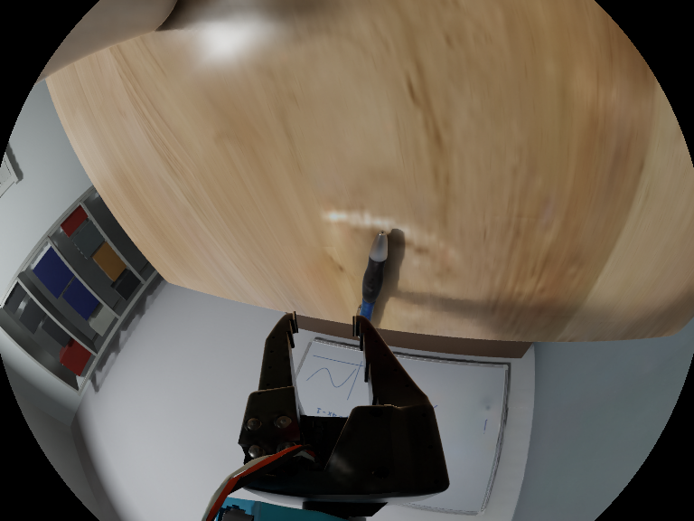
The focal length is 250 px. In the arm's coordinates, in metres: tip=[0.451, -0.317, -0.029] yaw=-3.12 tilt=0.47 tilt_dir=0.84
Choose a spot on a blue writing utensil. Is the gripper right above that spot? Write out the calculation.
Blue writing utensil: at (370, 278)
Where the gripper would land: (352, 268)
Gap right in the image ≈ 0.014 m
Gap up in the image ≈ 0.011 m, ignoring height (the point only appears below the landing spot because of the viewpoint)
Image right, in the arm's axes = (cos(yaw), sin(yaw)) = (cos(-3.12), sin(-3.12)) = (-1.000, -0.022)
Image up, in the arm's axes = (-sin(yaw), cos(yaw)) = (0.022, -1.000)
Move = gap right · image right + gap up · image up = 0.014 · (-1.000, -0.022) + 0.011 · (0.022, -1.000) = (-0.014, -0.011) m
New position = tip + move = (0.451, -0.317) + (-0.014, -0.011) = (0.437, -0.328) m
Distance to move = √((-0.014)² + (-0.011)²) = 0.018 m
Lined up (within 0.02 m)? 0.018 < 0.02, so yes
